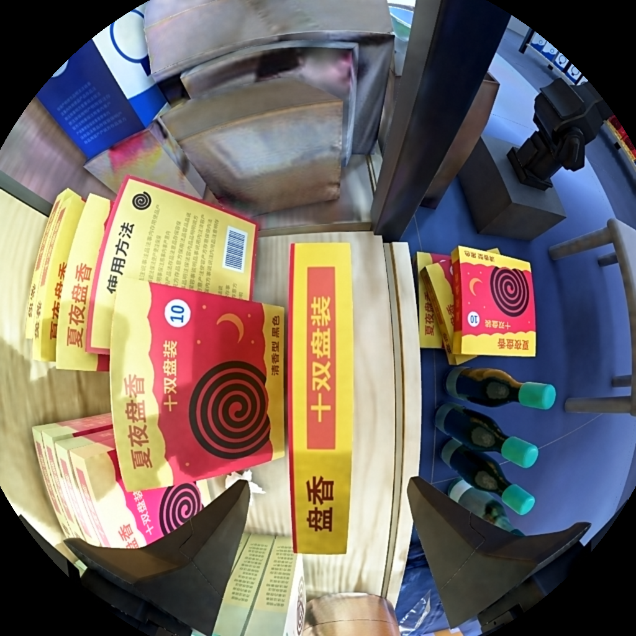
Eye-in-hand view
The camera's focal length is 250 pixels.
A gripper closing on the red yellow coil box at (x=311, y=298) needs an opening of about 2.3 cm.
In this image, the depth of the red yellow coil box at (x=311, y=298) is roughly 8.8 cm.
